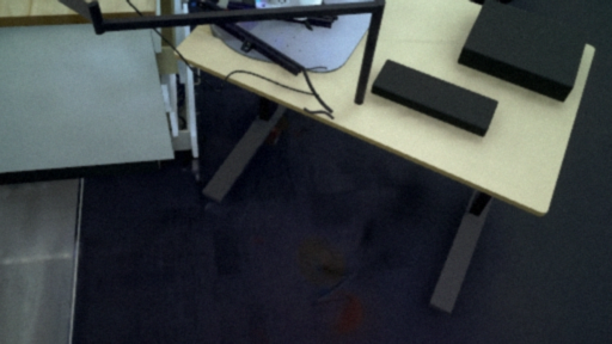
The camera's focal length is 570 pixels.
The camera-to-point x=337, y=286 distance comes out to 2.12 m.
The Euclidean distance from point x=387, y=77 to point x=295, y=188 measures 0.89 m.
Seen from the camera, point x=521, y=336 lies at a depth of 2.07 m.
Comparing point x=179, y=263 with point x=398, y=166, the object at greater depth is point x=398, y=166.
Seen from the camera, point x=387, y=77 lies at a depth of 1.57 m.
